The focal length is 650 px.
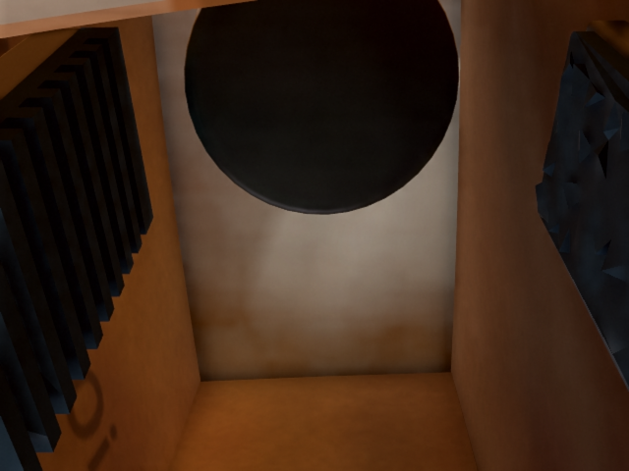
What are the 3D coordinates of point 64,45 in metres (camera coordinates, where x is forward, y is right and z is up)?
(0.064, -0.025, 0.019)

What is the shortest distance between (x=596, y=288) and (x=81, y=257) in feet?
0.158

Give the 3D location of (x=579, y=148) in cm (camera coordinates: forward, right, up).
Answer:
(6.4, 2.6, 0.9)

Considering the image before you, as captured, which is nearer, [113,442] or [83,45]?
[83,45]

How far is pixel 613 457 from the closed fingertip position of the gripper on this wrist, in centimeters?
7.9

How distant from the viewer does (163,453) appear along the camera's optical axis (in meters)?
0.238

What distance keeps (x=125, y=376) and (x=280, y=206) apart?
160 mm

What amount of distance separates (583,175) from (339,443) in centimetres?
21.1

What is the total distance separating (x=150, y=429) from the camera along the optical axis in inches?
9.10

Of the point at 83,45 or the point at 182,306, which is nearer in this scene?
the point at 83,45

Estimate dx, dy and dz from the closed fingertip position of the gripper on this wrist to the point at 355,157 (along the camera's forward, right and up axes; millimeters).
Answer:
(1, 2, -3)

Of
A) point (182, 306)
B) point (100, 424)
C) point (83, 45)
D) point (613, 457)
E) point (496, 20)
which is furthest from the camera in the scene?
point (182, 306)

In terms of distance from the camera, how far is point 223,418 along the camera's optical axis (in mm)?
272

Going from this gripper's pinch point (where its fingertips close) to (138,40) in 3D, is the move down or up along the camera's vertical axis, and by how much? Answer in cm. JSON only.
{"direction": "up", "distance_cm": 5.8}

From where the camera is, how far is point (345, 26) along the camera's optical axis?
71 millimetres

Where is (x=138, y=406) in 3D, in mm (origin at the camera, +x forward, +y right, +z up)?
(224, -61, -59)

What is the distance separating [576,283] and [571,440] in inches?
3.74

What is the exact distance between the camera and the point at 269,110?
0.243 ft

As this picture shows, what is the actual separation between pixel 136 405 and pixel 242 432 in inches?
2.17

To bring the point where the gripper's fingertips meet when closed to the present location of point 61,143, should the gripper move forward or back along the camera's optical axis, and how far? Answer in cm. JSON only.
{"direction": "back", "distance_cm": 2.0}

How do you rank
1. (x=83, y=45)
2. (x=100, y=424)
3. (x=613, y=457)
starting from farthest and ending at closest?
(x=100, y=424), (x=613, y=457), (x=83, y=45)

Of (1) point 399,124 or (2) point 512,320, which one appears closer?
(1) point 399,124

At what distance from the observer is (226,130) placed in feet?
0.246

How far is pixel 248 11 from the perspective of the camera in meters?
0.070

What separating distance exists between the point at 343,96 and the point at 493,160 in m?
0.144

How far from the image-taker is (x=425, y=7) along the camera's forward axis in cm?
7.1

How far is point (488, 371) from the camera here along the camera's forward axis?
232mm
